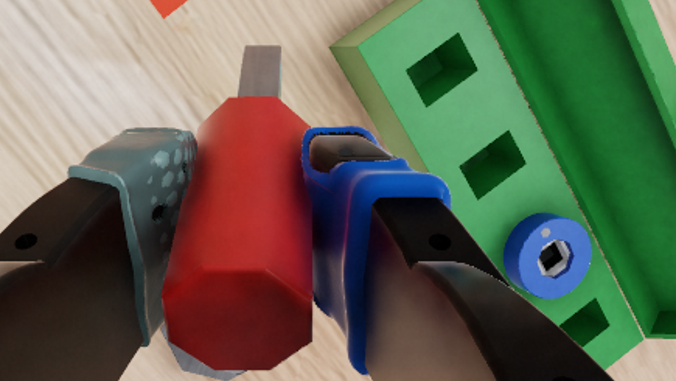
To fit around the blue wheel, the fingers should spread 34 millimetres.
The blue wheel is at a depth of 293 millimetres.
